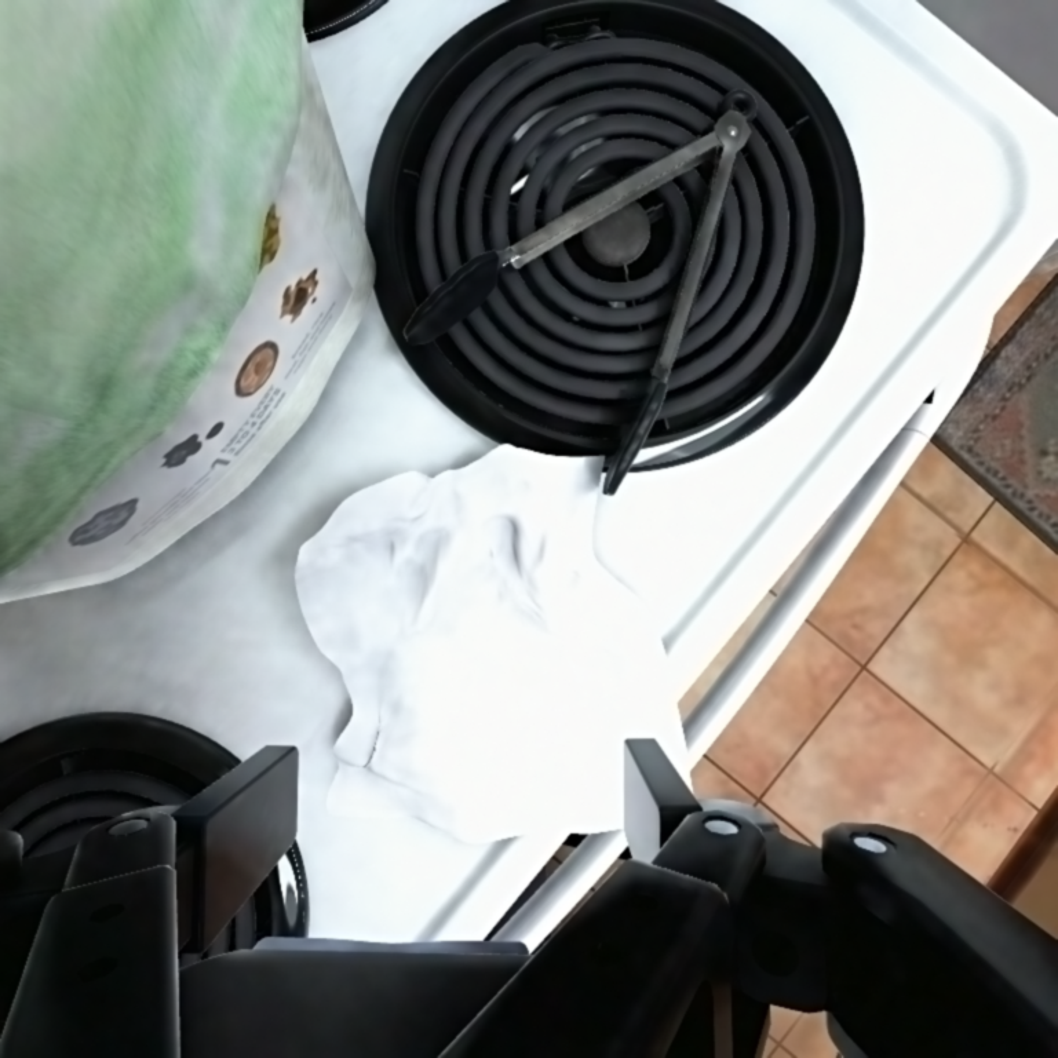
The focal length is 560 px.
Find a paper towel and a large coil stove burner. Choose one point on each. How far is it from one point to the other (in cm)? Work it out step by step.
Paper towel: pixel (495, 576), depth ≈ 26.5 cm
Large coil stove burner: pixel (539, 57), depth ≈ 27.3 cm
Gap across the image ≈ 25.3 cm
Depth gap = 27.3 − 26.5 = 0.8 cm
Total distance = √(gap across the image² + depth gap²) = √(25.3² + 0.8²) = 25.3 cm
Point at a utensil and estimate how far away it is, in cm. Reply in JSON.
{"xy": [463, 288], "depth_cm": 24.1}
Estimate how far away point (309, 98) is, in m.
0.16
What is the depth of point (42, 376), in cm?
10.5
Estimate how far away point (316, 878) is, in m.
0.27
